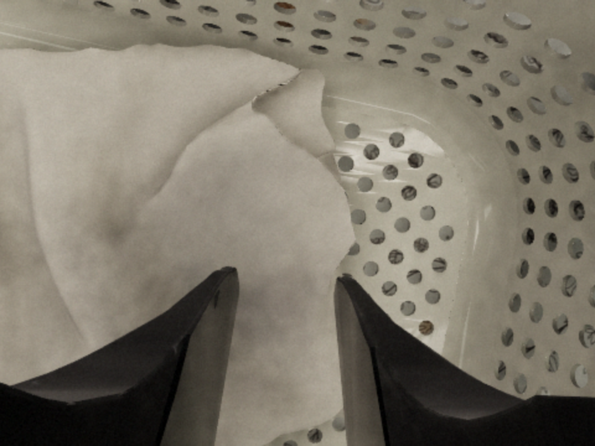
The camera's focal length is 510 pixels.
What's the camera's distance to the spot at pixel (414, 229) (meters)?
Somewhere near 0.203 meters.
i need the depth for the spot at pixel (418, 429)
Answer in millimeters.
It's 65 millimeters away.
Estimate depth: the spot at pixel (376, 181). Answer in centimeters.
20.1 centimeters or so.
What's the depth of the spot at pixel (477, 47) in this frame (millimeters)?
Maybe 154 millimeters.
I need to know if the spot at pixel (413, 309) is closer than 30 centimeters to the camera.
yep
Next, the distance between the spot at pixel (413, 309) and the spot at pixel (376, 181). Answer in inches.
My estimate is 2.2 inches.
